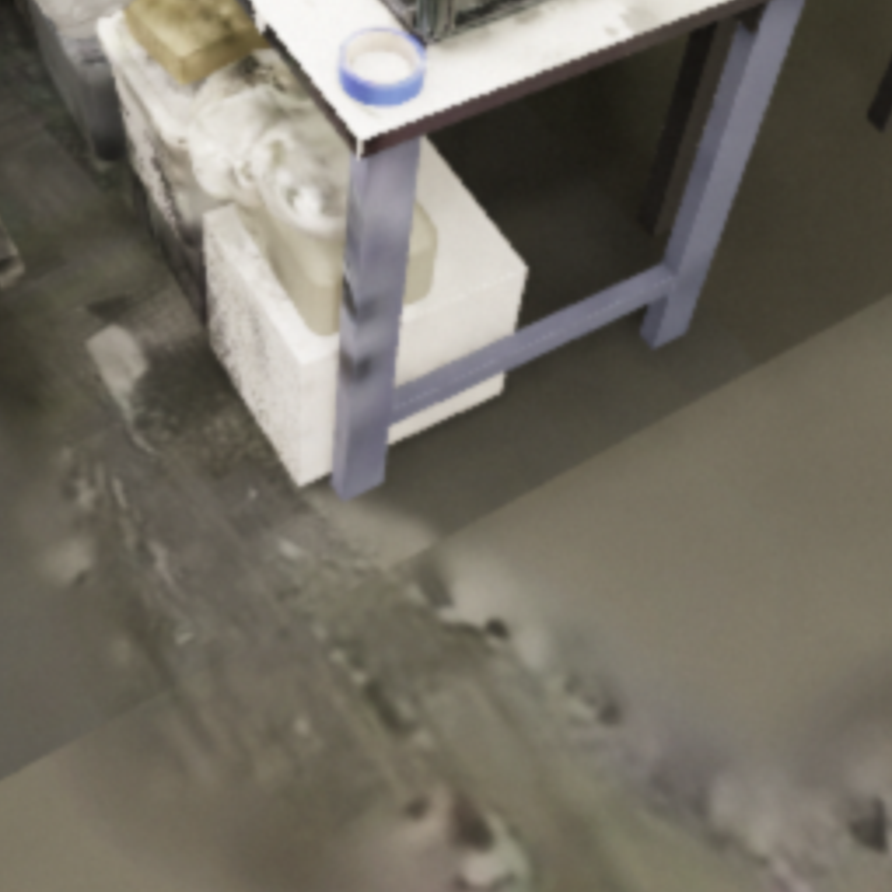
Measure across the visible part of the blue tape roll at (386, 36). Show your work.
True size: about 10.0 cm
Edges: (335, 68), (425, 68)
Apparent size = 425 - 335 = 90 px
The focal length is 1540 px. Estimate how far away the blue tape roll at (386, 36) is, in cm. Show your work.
Distance = focal length * true size / apparent size = 1540 * 10.0 / 90 = 171.1 cm
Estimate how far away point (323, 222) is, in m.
1.981
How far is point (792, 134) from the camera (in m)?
3.036
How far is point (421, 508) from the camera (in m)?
2.421
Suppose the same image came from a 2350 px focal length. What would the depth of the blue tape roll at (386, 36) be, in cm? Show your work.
Distance = focal length * true size / apparent size = 2350 * 10.0 / 90 = 261.1 cm
